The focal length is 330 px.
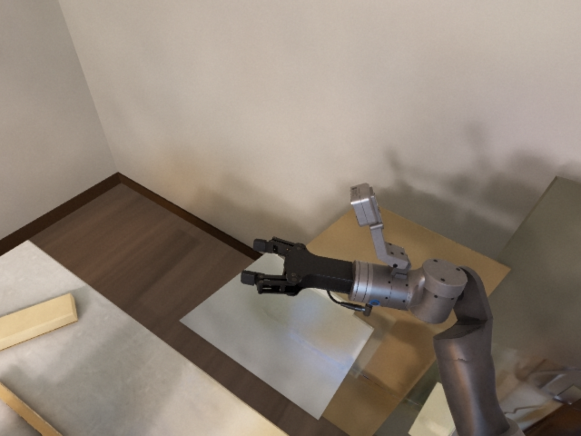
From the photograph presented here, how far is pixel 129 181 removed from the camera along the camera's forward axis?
81.54 inches

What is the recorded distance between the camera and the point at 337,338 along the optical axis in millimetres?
1093

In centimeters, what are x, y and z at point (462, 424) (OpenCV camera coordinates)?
(20.9, 25.2, 40.5)

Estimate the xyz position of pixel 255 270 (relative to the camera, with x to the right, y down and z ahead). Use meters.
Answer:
(-0.122, 0.183, 1.158)

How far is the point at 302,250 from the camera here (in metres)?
0.490

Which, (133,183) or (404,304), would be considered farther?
(133,183)

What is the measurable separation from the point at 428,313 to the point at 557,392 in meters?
0.767

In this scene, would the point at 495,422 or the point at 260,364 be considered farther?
the point at 260,364

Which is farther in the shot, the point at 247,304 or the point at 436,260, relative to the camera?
the point at 247,304

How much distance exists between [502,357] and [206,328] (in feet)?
3.595

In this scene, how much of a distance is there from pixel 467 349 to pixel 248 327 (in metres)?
1.008

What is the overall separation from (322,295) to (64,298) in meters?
0.684

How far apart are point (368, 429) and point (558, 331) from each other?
74.7 centimetres

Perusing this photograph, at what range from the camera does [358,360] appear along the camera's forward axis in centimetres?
109.9

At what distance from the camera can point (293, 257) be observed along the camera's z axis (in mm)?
473

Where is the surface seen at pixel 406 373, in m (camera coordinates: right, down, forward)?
(0.354, 0.478, 1.021)

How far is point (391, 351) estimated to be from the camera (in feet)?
3.325

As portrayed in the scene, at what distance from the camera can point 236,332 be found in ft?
4.457

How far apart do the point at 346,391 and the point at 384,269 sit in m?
0.923

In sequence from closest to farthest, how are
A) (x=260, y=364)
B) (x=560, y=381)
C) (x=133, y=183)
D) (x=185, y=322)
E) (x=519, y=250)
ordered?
(x=519, y=250), (x=560, y=381), (x=260, y=364), (x=185, y=322), (x=133, y=183)

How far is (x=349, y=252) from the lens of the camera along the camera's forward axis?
3.084 ft

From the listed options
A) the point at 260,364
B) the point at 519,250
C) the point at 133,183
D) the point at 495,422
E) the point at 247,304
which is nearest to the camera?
the point at 495,422

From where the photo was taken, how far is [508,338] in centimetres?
85.8
